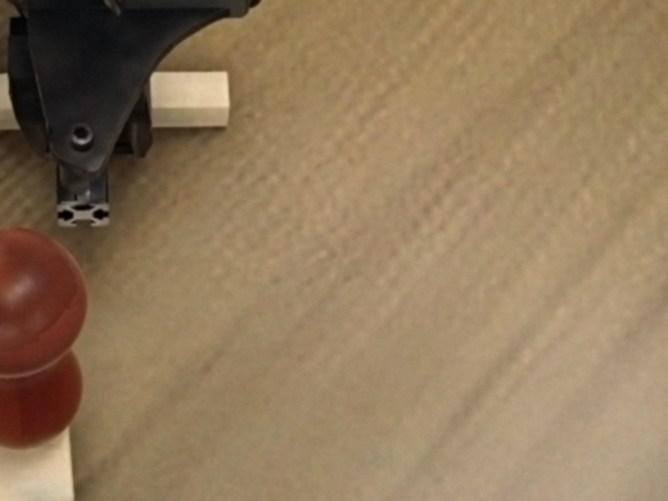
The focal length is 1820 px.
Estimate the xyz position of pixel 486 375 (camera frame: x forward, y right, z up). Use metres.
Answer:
(0.414, 0.035, -0.029)

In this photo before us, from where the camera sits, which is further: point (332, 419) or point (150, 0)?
point (332, 419)

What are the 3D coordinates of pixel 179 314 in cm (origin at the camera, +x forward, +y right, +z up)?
(41.3, -3.5, -1.4)

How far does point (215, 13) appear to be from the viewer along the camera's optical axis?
371 mm

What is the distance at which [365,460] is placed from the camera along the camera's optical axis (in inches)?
15.82

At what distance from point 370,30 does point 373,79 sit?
0.014 metres

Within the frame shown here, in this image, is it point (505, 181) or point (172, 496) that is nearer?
point (172, 496)

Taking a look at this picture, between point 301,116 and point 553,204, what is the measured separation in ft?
0.211

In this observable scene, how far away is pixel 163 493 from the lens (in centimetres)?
39.4

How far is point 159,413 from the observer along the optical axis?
1.318ft

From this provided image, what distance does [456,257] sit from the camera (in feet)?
1.399

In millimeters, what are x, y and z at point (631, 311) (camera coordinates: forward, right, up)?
(425, 70, -14)

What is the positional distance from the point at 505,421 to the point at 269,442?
54 millimetres

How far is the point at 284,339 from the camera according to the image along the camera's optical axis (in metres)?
0.413

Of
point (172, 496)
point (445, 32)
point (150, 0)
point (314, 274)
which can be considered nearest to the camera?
point (150, 0)

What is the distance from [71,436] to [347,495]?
2.43 inches

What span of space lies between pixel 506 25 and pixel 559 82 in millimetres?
20

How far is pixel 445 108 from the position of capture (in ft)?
1.456

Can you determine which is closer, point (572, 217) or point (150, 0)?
point (150, 0)

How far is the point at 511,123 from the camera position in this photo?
44.4 centimetres

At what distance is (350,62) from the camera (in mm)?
447

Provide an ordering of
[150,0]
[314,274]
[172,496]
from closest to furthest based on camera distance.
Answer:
[150,0], [172,496], [314,274]

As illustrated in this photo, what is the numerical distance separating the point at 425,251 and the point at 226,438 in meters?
0.066
